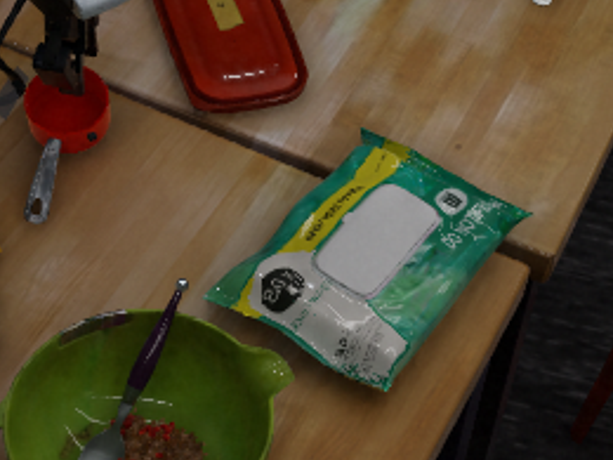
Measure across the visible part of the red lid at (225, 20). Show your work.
Physical size ≈ 11.9 cm
Edge pixels: (167, 43), (280, 0)
Size in the image = √((280 - 167)² + (43 - 0)²) = 121 px
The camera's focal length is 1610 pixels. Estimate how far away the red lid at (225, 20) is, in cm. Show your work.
Distance = focal length · physical size / size in the image = 1610 · 11.9 / 121 = 158.3 cm
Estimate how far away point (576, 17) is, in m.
1.597
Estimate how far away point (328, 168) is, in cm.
142.9
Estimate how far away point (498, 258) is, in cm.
137.8
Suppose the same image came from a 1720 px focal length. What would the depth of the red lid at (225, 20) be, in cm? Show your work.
Distance = focal length · physical size / size in the image = 1720 · 11.9 / 121 = 169.2 cm
